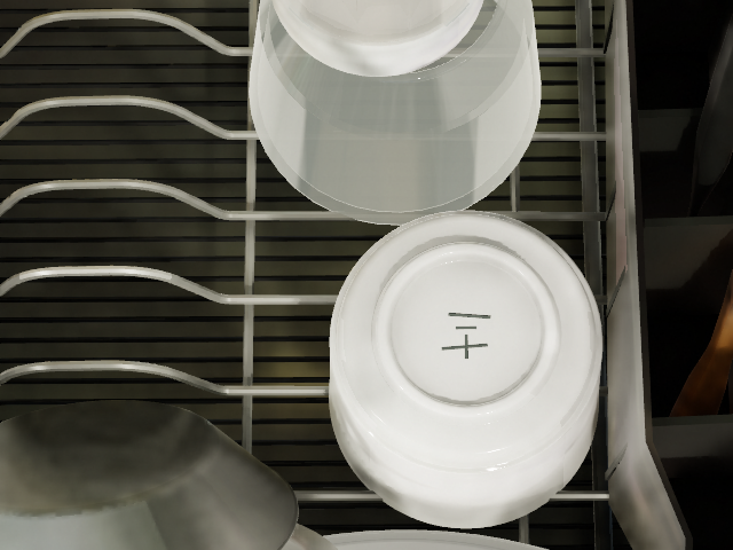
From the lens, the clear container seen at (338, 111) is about 62 cm away.
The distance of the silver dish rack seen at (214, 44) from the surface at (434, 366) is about 16 cm.
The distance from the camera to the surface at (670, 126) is 60 cm.
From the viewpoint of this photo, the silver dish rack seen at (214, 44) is 69 cm away.
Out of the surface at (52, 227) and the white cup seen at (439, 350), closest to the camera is the white cup seen at (439, 350).
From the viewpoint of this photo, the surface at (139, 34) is 77 cm away.
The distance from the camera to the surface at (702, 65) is 70 cm.
